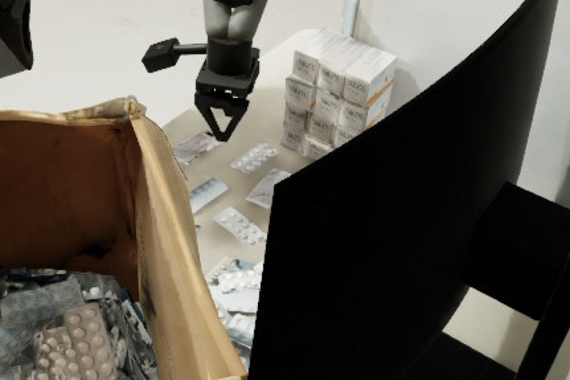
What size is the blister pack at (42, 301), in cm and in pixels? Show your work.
Physical size: about 7.7 cm
Edges: (1, 312), (82, 292)
Size in the image = sqrt((82 - 1)^2 + (312 - 292)^2) = 83 px
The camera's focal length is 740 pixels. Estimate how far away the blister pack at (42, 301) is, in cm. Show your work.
Depth = focal length * physical size / size in the image = 740 * 7.7 / 83 = 68.7 cm
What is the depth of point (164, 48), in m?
0.933
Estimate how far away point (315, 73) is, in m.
1.050
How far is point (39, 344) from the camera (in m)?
0.701
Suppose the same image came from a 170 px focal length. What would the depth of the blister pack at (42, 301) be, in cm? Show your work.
Depth = focal length * physical size / size in the image = 170 * 7.7 / 83 = 15.8 cm
